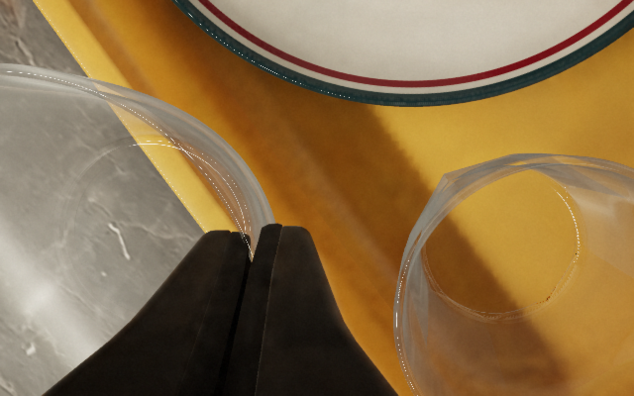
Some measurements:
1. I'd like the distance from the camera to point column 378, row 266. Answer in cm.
It's roughly 28.3 centimetres from the lens.
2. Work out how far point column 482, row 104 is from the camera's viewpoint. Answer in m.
Maybe 0.273 metres.
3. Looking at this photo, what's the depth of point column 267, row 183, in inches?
10.3 inches or so.
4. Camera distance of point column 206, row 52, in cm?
I'd say 27.1 centimetres.
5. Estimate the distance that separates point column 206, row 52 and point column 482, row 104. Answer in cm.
Estimated: 10.0 centimetres.
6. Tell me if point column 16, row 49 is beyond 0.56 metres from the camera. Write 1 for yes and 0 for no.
0
